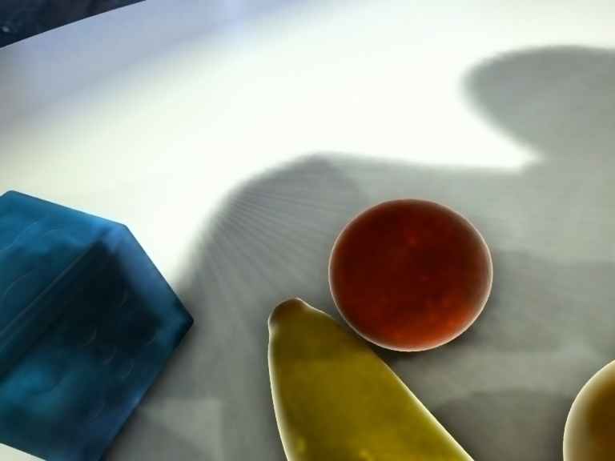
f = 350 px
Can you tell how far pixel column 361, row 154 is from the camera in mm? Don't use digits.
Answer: one hundred eighty-eight millimetres
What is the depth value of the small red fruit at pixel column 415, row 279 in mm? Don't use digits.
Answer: ninety-one millimetres
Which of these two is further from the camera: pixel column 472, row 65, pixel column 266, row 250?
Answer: pixel column 472, row 65
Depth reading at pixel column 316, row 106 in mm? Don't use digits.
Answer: two hundred twenty-eight millimetres
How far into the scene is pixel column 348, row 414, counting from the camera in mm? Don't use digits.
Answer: seventy-four millimetres
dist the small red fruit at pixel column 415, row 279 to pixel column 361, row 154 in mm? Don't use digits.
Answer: one hundred ten millimetres
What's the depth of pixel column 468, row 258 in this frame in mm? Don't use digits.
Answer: ninety-eight millimetres
